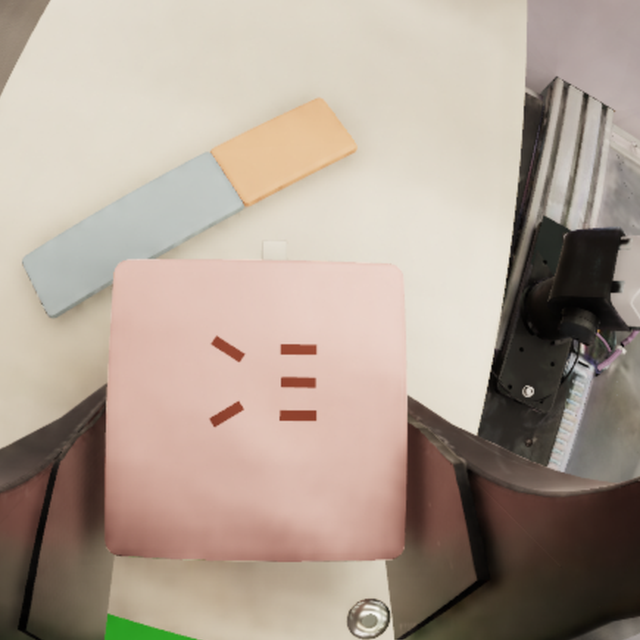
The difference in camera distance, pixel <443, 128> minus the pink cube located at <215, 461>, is 0.098 m.
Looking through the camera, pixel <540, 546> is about 0.062 m away.
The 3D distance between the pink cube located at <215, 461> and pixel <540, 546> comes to 0.061 m.
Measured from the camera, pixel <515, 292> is 0.572 m away.
